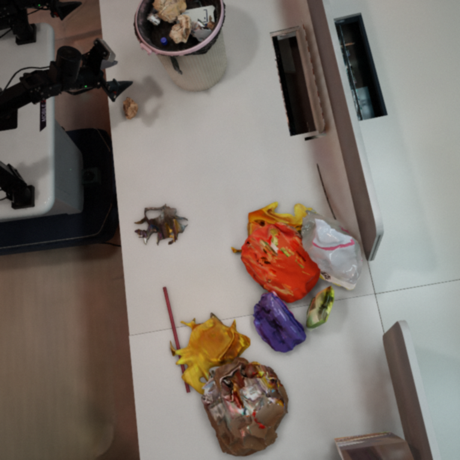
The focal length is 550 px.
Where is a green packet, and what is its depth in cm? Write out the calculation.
Position in the image: (324, 300)
Edge pixels: (311, 331), (327, 286)
Size in the image = √((327 − 311)² + (331 − 286)²) = 48 px
Real size ≈ 12.9 cm
Depth = focal length × real size ÷ size in the image = 550 × 12.9 ÷ 48 = 147.8 cm
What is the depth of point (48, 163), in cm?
175.7
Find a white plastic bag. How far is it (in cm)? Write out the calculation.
Position in the image: (327, 244)
Edge pixels: (302, 237), (362, 264)
Size in the image = √((362 − 302)² + (264 − 237)²) = 66 px
Real size ≈ 16.3 cm
Depth = focal length × real size ÷ size in the image = 550 × 16.3 ÷ 66 = 135.8 cm
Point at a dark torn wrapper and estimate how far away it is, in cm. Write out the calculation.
Position in the image: (166, 224)
Edge pixels: (144, 214), (177, 239)
Size in the image = √((177 − 144)² + (239 − 214)²) = 41 px
Real size ≈ 12.9 cm
Depth = focal length × real size ÷ size in the image = 550 × 12.9 ÷ 41 = 173.0 cm
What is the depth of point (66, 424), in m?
2.25
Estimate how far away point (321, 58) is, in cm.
163.0
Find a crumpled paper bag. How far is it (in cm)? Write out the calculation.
Position in the image: (242, 429)
Edge pixels: (230, 363), (265, 448)
Size in the image = √((265 − 230)² + (448 − 363)²) = 92 px
Real size ≈ 22.7 cm
Depth = focal length × real size ÷ size in the image = 550 × 22.7 ÷ 92 = 135.7 cm
